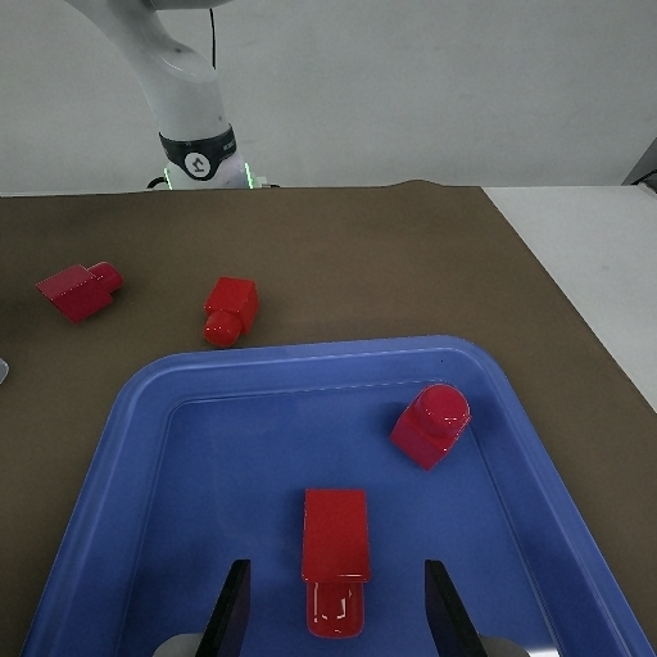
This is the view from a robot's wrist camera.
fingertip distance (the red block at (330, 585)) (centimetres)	2.8
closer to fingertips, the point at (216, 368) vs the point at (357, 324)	point at (216, 368)
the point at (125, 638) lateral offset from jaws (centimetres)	10.3 to the left
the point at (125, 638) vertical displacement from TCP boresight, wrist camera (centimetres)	5.4 down
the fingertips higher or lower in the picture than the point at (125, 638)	higher
